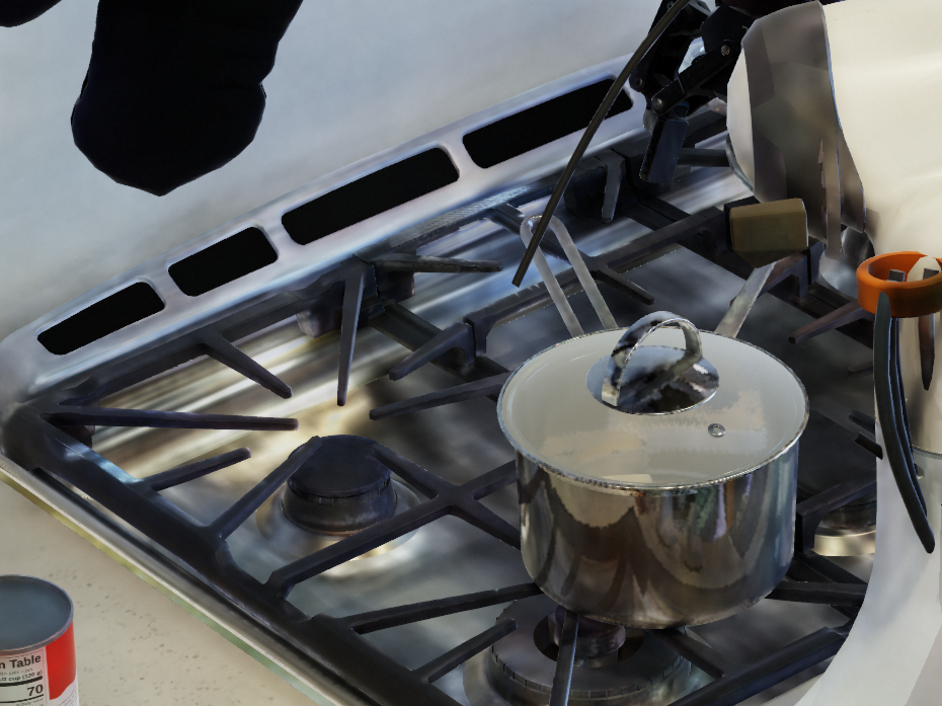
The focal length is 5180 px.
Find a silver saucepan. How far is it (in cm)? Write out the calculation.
Pixel: (725, 556)
Edges: (520, 540), (795, 531)
Size in the image = sqrt((795 - 520)^2 + (540 - 531)^2) = 275 px
True size: about 15.5 cm
Distance from the camera = focal length * true size / size in the image = 5180 * 15.5 / 275 = 292.0 cm
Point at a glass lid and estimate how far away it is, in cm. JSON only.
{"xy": [635, 420], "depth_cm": 289.3}
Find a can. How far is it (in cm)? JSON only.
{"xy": [14, 637], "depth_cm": 283.4}
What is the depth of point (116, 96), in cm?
285.3
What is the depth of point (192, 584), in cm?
304.2
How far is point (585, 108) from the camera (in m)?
3.434
